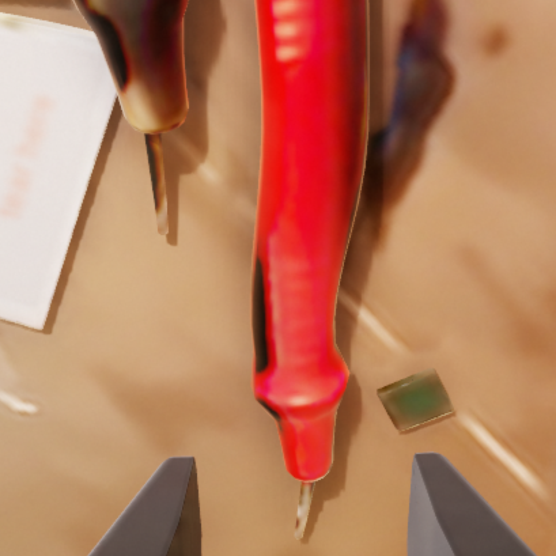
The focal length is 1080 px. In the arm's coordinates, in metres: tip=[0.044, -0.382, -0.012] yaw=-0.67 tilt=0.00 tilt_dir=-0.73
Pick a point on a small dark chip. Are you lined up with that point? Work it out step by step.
Small dark chip: at (411, 405)
Going straight down, the gripper lands at: (299, 364)
Gap right in the image ≈ 0.016 m
Gap up in the image ≈ -0.015 m
Image right, in the arm's axes = (cos(yaw), sin(yaw)) = (cos(-0.67), sin(-0.67)) = (0.784, -0.621)
Image up, in the arm's axes = (-sin(yaw), cos(yaw)) = (0.621, 0.784)
Move = gap right · image right + gap up · image up = 0.016 · (0.784, -0.621) + (-0.015) · (0.621, 0.784) = (0.003, -0.022) m
Goal = tip + move = (0.044, -0.382) + (0.003, -0.022) = (0.047, -0.404) m
Length of the move = √(0.003² + (-0.022)²) = 0.022 m
Lined up (within 0.02 m)? 0.022 ≥ 0.02, so no
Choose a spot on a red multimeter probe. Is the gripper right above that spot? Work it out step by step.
Red multimeter probe: at (324, 113)
Going straight down, the gripper lands at: (299, 364)
Gap right in the image ≈ 0.003 m
Gap up in the image ≈ 0.034 m
Image right, in the arm's axes = (cos(yaw), sin(yaw)) = (cos(-0.67), sin(-0.67)) = (0.784, -0.621)
Image up, in the arm's axes = (-sin(yaw), cos(yaw)) = (0.621, 0.784)
Move = gap right · image right + gap up · image up = 0.003 · (0.784, -0.621) + 0.034 · (0.621, 0.784) = (0.023, 0.025) m
Goal = tip + move = (0.044, -0.382) + (0.023, 0.025) = (0.067, -0.357) m
Length of the move = √(0.023² + 0.025²) = 0.034 m
Lined up (within 0.02 m)? 0.034 ≥ 0.02, so no
